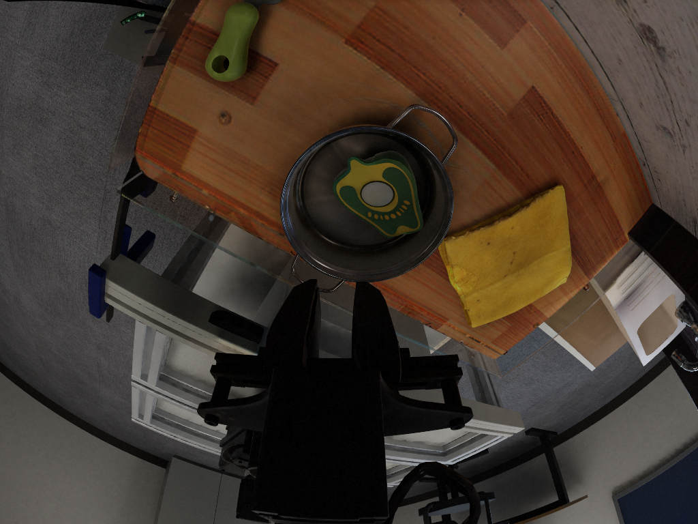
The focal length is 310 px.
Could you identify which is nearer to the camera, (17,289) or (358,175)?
(358,175)

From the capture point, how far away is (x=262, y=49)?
0.140 m

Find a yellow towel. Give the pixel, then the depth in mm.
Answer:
(508, 276), 234 mm

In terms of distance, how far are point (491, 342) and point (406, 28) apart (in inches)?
11.58

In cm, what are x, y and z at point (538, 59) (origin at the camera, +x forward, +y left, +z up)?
(13.8, -12.1, 12.9)

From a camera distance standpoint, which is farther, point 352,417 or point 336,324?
point 336,324

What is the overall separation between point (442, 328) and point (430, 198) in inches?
5.36

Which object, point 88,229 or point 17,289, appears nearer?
point 88,229

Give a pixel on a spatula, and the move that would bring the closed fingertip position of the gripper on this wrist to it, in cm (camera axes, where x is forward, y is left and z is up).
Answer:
[240, 16], offset (-3.4, 5.0, 14.7)

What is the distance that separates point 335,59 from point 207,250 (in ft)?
1.059

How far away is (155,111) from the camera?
15.5 centimetres

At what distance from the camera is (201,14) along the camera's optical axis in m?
0.123

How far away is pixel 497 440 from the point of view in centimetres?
49.3

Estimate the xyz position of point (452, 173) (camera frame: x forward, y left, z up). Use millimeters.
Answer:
(188, -69, 58)

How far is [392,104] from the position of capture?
163mm

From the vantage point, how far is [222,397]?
102 mm

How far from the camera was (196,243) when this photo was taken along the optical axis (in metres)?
0.400

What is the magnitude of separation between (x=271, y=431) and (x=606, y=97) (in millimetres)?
276

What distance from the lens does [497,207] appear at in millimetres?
202

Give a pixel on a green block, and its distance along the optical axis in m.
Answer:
[386,191], 0.170 m
